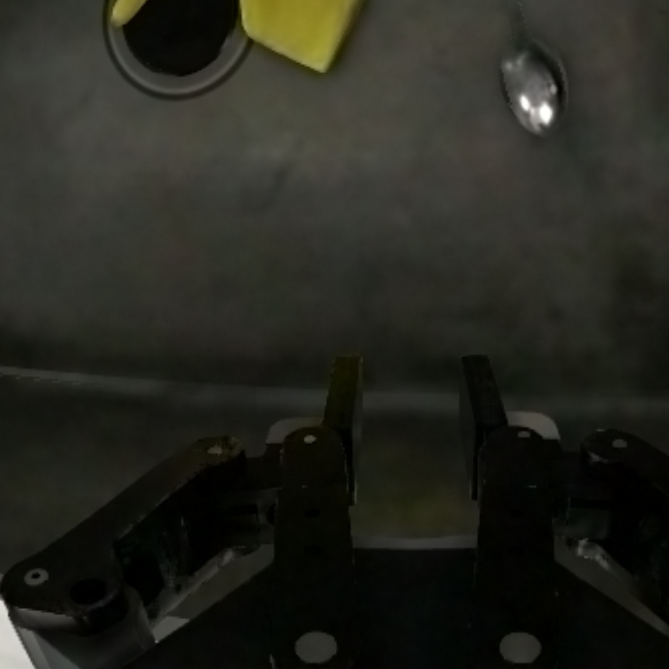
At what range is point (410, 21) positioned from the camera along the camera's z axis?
1.172ft

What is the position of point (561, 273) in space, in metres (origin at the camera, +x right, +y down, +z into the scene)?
(0.144, -0.038, 0.396)

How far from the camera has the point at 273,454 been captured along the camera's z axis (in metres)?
0.137

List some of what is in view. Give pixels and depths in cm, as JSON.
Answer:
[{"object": "steel spoon", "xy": [526, 63], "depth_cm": 34.4}]

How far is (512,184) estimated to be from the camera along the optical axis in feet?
1.253

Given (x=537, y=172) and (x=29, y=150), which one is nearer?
(x=537, y=172)

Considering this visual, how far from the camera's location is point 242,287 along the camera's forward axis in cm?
44.7

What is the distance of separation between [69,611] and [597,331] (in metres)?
0.386

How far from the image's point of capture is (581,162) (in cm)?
36.7

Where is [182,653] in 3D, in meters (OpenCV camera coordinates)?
(-0.022, 0.045, 0.083)

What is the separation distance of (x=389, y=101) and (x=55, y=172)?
25.3 cm

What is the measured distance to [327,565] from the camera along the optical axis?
0.093m

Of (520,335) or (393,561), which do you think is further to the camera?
(520,335)

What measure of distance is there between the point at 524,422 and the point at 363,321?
29.8 cm

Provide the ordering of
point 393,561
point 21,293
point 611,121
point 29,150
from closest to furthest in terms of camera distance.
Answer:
point 393,561, point 611,121, point 29,150, point 21,293

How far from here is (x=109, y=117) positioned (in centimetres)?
42.1

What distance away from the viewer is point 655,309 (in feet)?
1.283

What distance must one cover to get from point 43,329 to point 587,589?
1.635ft
